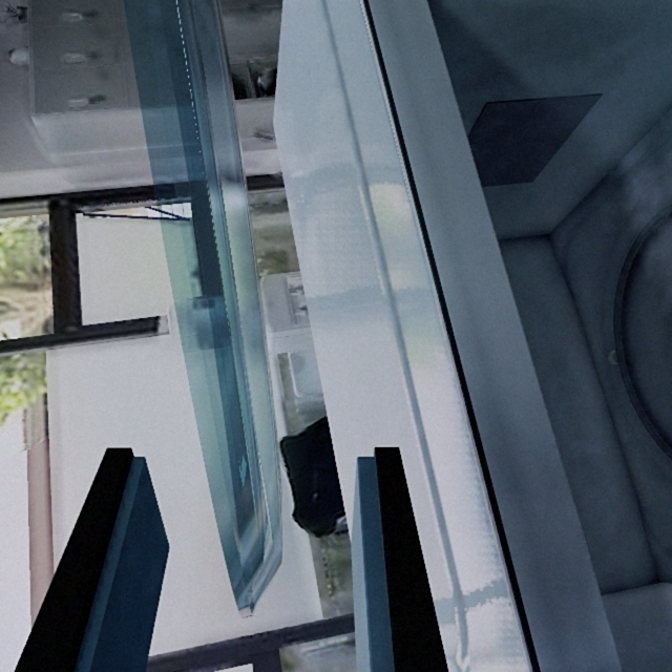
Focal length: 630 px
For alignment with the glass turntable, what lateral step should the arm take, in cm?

0.4 centimetres left.

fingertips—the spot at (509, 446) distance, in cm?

11.3 centimetres.

